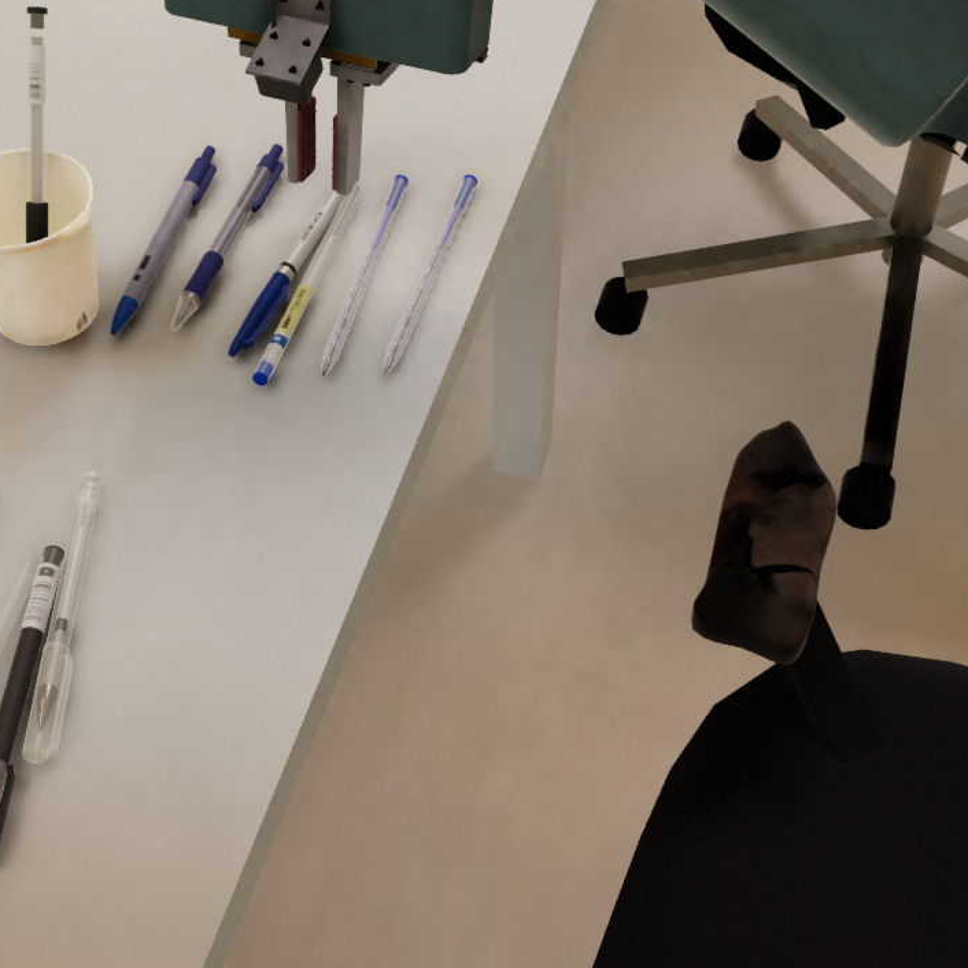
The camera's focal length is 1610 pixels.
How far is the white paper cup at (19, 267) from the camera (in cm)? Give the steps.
True span ≈ 9.1 cm
Opposite edges: (13, 149), (23, 343)
Apparent span = √((23 - 13)² + (343 - 149)²) = 194 px
Depth = focal length × true span / apparent span = 1610 × 9.1 / 194 = 75.5 cm
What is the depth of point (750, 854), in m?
0.873
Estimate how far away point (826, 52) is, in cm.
31.7
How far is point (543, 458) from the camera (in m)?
1.652
